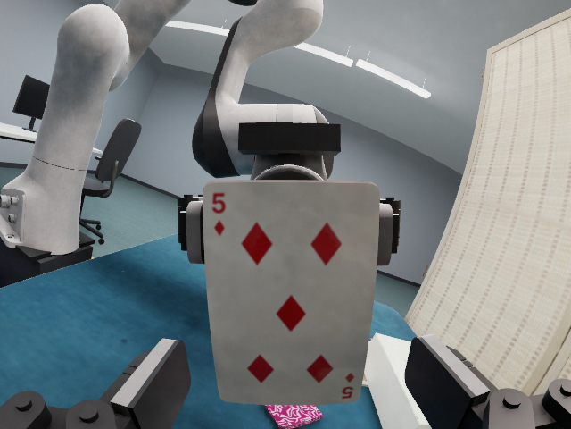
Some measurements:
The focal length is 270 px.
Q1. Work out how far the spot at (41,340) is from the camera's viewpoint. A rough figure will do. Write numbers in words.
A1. Seven inches

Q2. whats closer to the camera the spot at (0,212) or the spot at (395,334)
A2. The spot at (0,212)

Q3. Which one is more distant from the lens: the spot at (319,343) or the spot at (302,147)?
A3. The spot at (302,147)

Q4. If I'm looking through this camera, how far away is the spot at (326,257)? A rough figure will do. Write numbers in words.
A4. Three inches

